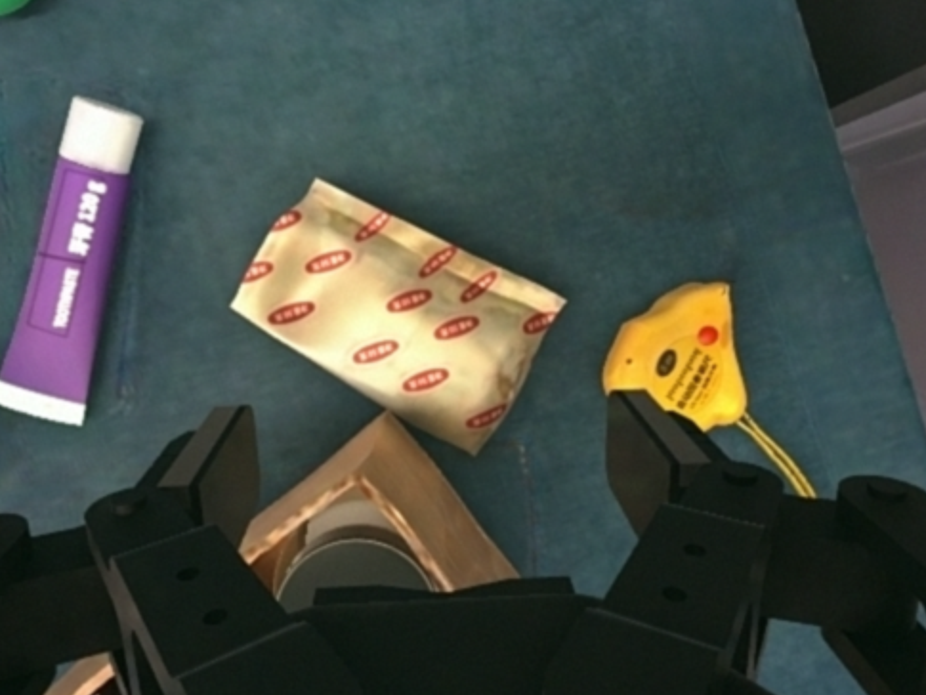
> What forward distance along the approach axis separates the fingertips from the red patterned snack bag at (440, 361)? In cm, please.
20.2
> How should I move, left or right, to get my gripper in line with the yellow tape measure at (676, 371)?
right
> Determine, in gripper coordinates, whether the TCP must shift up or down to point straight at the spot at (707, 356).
down
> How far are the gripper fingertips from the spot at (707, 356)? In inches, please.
9.8
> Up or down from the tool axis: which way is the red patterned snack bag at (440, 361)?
down
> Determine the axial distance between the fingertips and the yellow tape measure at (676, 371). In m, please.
0.196
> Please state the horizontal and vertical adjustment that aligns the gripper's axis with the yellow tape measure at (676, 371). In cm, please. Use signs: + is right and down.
[12.7, 5.5]
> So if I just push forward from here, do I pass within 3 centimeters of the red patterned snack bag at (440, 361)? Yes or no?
no
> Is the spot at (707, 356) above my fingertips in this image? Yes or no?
yes
